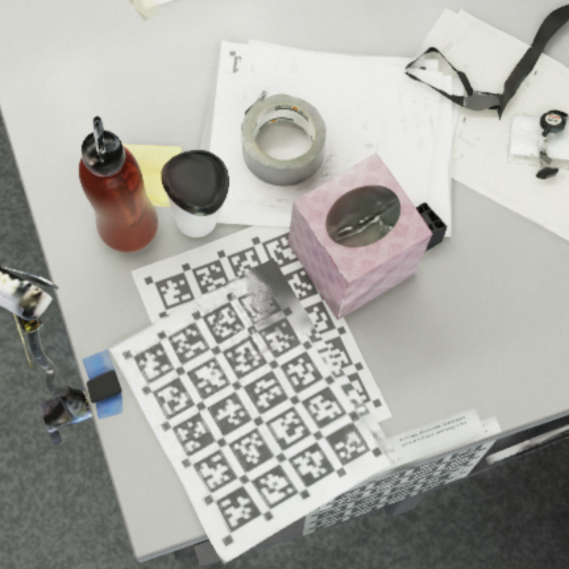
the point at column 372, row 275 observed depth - 1.3 m.
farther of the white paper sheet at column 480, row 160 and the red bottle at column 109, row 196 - The white paper sheet.
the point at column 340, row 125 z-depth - 1.5 m.
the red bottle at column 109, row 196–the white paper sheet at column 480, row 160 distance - 0.5 m.
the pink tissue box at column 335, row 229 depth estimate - 1.3 m.
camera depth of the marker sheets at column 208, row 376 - 1.4 m.
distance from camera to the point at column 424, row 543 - 2.1 m.
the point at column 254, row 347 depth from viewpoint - 1.4 m.
